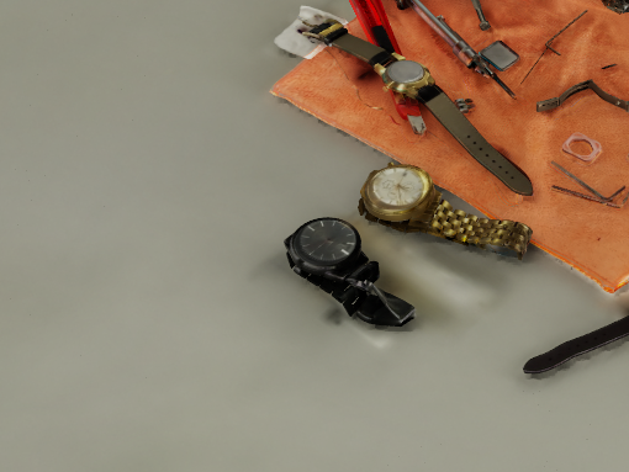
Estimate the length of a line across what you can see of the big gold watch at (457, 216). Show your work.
Actual span ≈ 11.6 cm
Edge pixels: (364, 183), (529, 242)
Span in pixels = √((529 - 364)² + (242 - 183)²) = 175 px
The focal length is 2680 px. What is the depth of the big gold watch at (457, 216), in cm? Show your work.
Depth = focal length × actual span / span in pixels = 2680 × 11.6 / 175 = 177.6 cm
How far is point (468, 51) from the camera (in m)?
1.821
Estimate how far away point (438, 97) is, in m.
1.790
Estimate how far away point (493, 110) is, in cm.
180.2
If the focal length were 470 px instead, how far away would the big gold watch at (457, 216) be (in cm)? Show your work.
Depth = focal length × actual span / span in pixels = 470 × 11.6 / 175 = 31.2 cm
